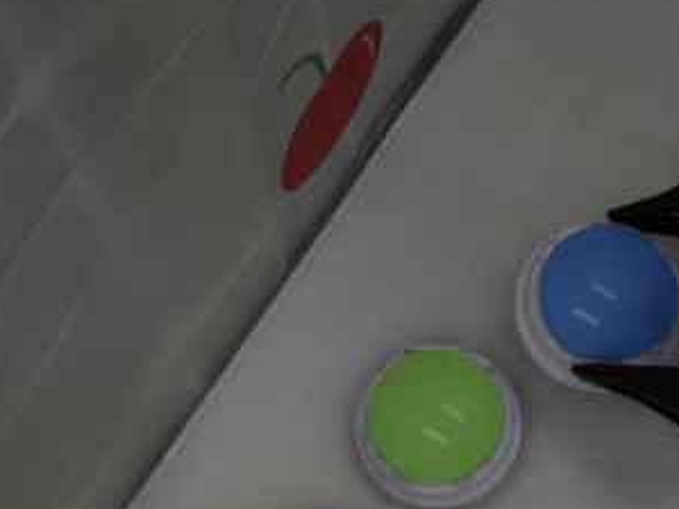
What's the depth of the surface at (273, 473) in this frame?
1052 millimeters.

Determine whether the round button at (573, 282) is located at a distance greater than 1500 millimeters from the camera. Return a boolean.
False

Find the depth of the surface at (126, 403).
971 millimeters.

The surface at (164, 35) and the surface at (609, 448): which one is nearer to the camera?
The surface at (164, 35).

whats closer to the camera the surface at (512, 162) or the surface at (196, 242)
The surface at (196, 242).

